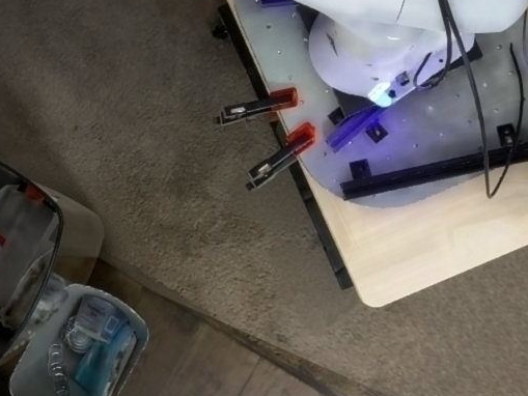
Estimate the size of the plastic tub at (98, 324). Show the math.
Real size ~ 9.4 cm
Edge pixels: (78, 309), (118, 329)
Size in pixels = sqrt((118 - 78)**2 + (329 - 309)**2) = 45 px
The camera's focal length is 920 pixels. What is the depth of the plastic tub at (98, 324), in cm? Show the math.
Depth = focal length * real size / size in pixels = 920 * 9.4 / 45 = 192.2 cm
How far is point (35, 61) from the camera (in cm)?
212.8
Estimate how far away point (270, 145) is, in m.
2.069
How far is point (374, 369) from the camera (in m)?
2.032
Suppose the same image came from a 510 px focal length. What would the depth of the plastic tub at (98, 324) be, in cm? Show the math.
Depth = focal length * real size / size in pixels = 510 * 9.4 / 45 = 106.5 cm
